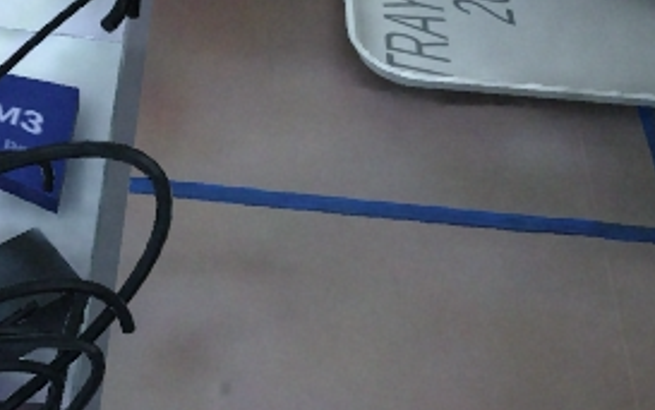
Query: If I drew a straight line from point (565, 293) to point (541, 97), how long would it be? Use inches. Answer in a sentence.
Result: Measured in 3D, the distance from point (565, 293) to point (541, 97) is 4.4 inches.
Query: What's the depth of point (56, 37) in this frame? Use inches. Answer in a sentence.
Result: The range from the camera to point (56, 37) is 25.2 inches.
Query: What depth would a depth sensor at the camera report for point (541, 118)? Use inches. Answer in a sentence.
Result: From the lens, point (541, 118) is about 20.9 inches away.
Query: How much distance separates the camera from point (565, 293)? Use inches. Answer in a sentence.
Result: The distance between the lens and point (565, 293) is 18.1 inches.
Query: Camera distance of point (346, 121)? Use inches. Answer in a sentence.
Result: Point (346, 121) has a depth from the camera of 20.0 inches.
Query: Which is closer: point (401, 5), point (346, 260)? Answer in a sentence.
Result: Of point (401, 5) and point (346, 260), nearest the camera position is point (346, 260).
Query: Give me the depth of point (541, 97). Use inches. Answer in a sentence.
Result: In this image, the depth of point (541, 97) is roughly 21.0 inches.
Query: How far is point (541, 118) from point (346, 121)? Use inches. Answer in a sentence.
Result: As the crow flies, point (541, 118) to point (346, 121) is 3.7 inches.
